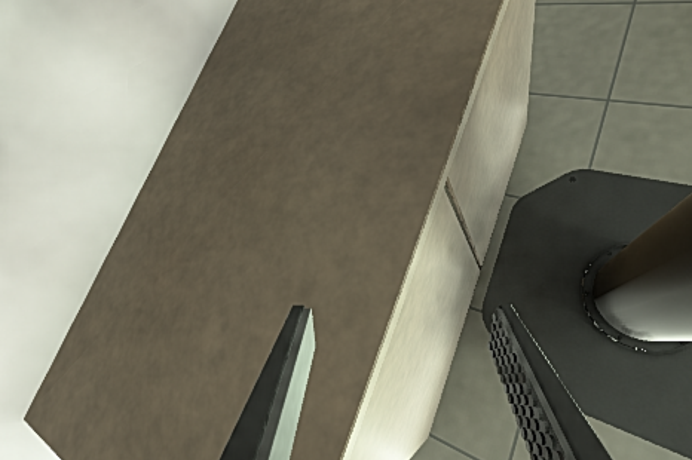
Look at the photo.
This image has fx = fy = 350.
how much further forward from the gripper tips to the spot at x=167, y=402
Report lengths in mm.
181 mm

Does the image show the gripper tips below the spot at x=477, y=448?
No

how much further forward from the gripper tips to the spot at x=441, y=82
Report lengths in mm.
357 mm

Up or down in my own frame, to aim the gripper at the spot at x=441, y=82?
Up

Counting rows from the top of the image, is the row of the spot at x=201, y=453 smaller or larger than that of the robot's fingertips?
Larger

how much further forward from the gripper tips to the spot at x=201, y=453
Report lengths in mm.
131 mm

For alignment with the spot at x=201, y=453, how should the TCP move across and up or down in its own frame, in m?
0.217 m left, then 0.314 m down

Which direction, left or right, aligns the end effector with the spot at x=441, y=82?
Right

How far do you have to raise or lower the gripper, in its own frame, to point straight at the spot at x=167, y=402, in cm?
29.3 cm down

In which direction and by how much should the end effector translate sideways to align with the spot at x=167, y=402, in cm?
27.9 cm left

